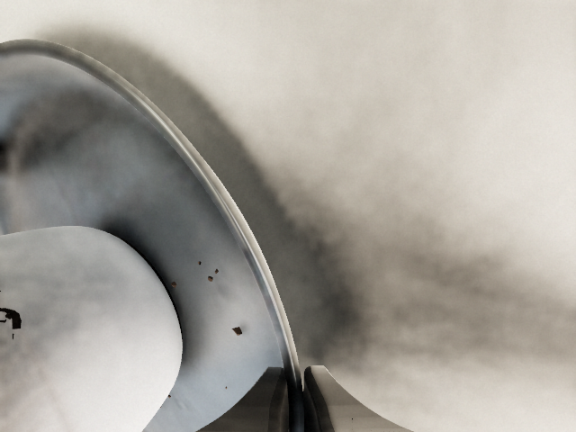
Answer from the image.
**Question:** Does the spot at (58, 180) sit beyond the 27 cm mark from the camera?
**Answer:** no

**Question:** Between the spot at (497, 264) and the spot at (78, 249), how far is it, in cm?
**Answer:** 12.5 cm

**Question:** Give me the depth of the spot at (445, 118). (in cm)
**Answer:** 9.5 cm

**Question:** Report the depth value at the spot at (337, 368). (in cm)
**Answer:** 13.8 cm

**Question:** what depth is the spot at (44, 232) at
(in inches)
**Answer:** 5.6 in

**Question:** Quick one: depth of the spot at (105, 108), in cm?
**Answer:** 14.1 cm

